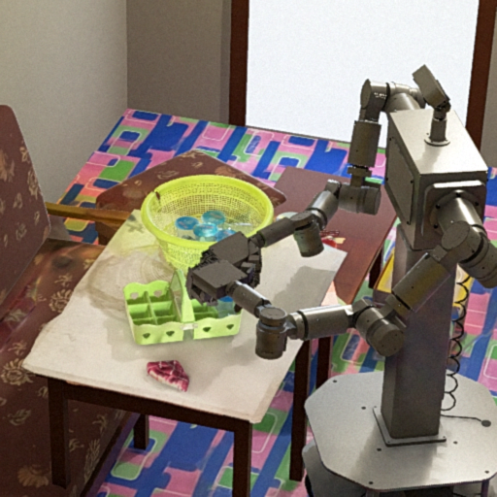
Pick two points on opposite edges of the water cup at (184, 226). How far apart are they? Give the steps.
Actual span ≈ 5.7 cm
Opposite edges: (174, 225), (194, 228)
Span in pixels = √((194 − 174)² + (228 − 225)²) = 20 px
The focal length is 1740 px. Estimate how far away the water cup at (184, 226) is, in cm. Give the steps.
Depth = focal length × actual span ÷ span in pixels = 1740 × 5.7 ÷ 20 = 495.9 cm
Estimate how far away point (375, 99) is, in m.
4.728
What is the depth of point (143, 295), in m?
4.660
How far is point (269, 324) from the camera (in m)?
4.009
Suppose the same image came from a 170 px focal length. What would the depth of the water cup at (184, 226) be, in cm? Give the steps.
Depth = focal length × actual span ÷ span in pixels = 170 × 5.7 ÷ 20 = 48.5 cm
